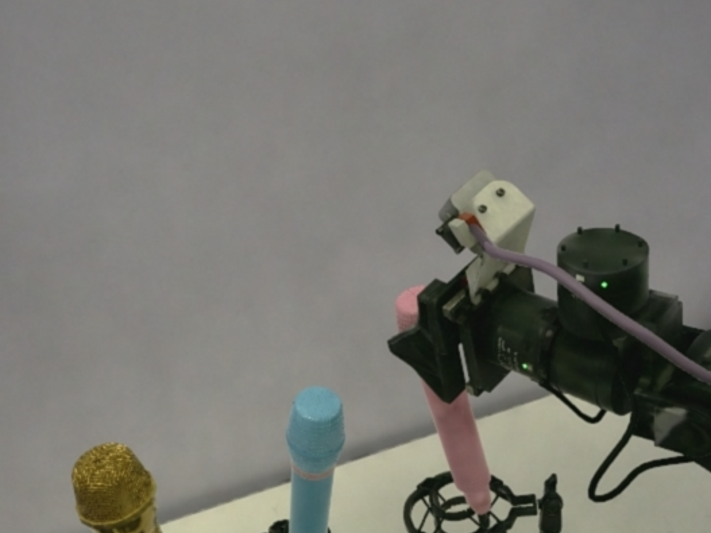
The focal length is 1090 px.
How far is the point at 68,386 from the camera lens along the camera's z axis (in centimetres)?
107.7

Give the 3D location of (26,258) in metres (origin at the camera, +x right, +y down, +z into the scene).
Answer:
(-0.298, -0.007, 0.980)

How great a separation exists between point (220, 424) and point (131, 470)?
538 millimetres

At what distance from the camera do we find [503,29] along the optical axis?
1059mm

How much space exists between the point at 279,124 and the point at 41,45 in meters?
0.233

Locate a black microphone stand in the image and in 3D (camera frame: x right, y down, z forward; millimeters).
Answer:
[553,517], at (178, 225, 979)

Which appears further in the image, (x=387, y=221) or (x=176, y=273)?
(x=387, y=221)

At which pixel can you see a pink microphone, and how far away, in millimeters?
[464,432], 895 millimeters

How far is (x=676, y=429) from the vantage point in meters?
0.660

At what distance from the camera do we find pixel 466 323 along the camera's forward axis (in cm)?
74.5

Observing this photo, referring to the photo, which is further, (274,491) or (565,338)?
(274,491)

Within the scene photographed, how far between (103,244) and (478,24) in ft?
1.351

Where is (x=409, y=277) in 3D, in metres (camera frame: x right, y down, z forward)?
(0.059, 0.012, 1.184)

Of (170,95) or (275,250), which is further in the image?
(275,250)

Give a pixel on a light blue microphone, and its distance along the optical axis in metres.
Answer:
[312, 477], 0.844 metres

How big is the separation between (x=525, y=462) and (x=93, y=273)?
565 millimetres

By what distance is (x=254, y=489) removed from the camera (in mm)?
1266

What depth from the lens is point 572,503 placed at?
123.0 cm

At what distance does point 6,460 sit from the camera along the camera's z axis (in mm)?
1096

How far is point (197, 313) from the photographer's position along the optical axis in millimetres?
1094
